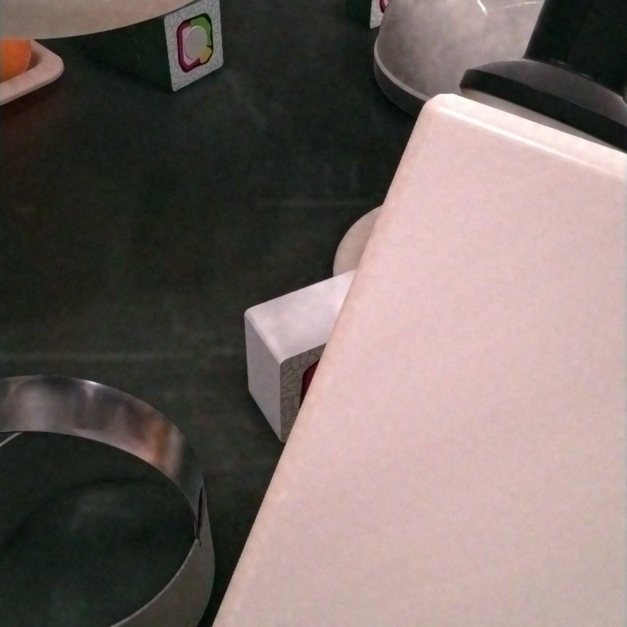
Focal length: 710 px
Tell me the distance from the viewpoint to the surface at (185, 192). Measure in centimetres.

29.1 centimetres

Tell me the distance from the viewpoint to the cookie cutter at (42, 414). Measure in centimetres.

12.6 centimetres

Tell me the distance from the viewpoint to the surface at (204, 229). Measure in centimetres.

27.4 centimetres

